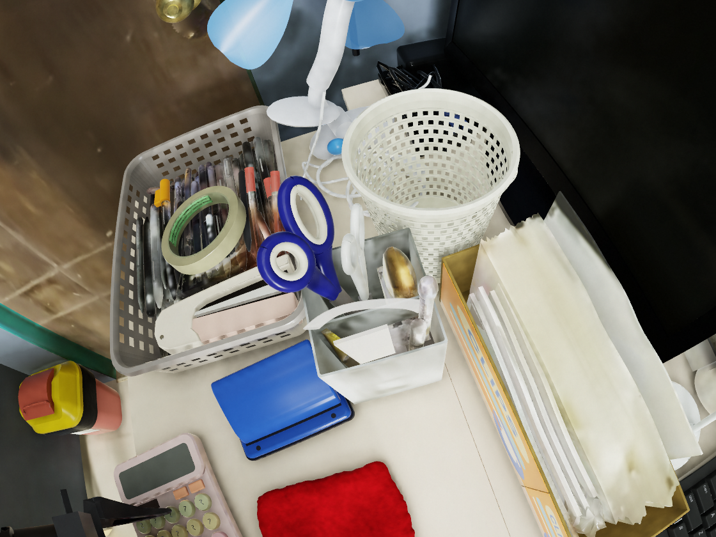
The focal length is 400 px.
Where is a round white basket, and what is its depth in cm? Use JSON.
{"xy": [453, 221], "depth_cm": 27.9}
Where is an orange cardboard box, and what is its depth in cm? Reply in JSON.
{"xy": [458, 313], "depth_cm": 32.8}
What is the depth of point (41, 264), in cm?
63.3
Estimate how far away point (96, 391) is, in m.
0.924
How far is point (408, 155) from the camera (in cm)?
37.7
